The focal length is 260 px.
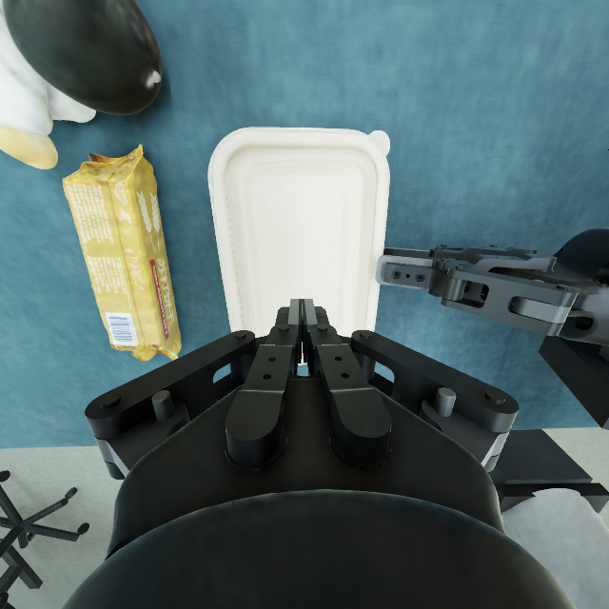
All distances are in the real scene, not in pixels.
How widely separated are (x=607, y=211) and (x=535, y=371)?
19.0 centimetres

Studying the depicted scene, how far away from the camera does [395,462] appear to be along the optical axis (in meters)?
0.059

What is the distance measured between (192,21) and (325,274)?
21.4 centimetres

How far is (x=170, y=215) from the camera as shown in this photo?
0.813ft

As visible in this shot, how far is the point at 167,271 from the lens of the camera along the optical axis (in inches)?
10.30

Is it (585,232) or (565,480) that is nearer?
(585,232)

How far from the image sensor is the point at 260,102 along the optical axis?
0.704ft

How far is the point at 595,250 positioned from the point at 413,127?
159 mm

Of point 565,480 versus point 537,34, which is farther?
point 565,480

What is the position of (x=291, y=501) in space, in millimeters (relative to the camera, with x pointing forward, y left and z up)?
(28, 1, -21)

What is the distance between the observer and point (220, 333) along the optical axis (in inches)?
11.77

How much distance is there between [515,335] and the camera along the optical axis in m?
0.306

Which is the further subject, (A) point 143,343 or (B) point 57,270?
(B) point 57,270

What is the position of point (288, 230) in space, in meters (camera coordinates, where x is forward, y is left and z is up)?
(0.188, 0.011, 0.053)

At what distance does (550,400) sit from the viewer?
347 mm

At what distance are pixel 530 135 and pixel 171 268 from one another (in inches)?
13.96

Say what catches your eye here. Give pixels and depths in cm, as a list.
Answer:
- gold biscuit packet (135, 255): 21.2 cm

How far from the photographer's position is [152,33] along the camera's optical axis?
0.171 meters
